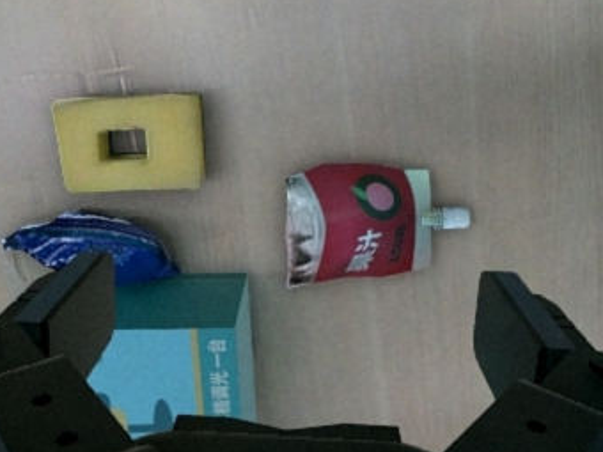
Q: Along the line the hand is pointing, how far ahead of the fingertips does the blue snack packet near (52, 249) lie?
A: about 279 millimeters
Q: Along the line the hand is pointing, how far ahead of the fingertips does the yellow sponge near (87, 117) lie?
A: about 279 millimeters
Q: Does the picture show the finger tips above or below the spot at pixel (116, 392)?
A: above
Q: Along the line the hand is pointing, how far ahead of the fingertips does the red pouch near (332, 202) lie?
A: about 283 millimeters
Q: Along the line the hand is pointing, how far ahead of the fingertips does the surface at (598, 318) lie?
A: about 308 millimeters
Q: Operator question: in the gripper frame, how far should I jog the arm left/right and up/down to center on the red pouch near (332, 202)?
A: 20 millimeters to the right, 64 millimeters down
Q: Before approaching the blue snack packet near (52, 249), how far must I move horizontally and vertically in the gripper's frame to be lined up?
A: 182 millimeters to the left, 100 millimeters down
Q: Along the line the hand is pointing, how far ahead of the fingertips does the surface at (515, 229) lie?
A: about 309 millimeters
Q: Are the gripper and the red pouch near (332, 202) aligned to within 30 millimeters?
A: no
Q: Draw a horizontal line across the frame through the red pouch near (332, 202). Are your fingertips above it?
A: no
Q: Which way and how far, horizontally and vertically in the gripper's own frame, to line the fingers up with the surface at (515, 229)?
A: 158 millimeters to the right, 92 millimeters down
